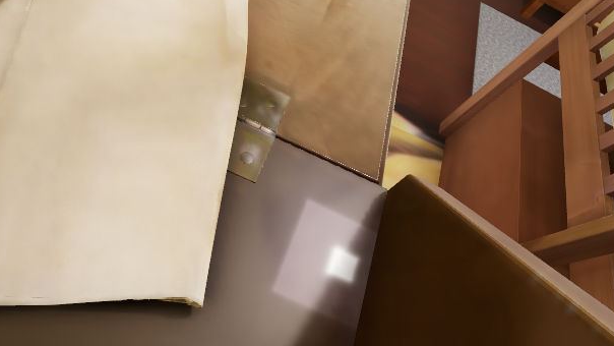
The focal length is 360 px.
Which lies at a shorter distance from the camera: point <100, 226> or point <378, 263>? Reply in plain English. Point <100, 226> is the nearer one.
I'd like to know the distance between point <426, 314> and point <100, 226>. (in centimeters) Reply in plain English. ~11.2 cm
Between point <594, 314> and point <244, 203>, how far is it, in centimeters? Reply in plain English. Roughly 11.7 cm in a straight line.
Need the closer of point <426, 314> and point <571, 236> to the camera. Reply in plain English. Point <426, 314> is closest.
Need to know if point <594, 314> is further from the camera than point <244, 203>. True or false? False
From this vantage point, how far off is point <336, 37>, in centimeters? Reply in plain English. Looks like 24.6 cm.
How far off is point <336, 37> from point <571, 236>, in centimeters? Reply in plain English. About 55.4 cm.
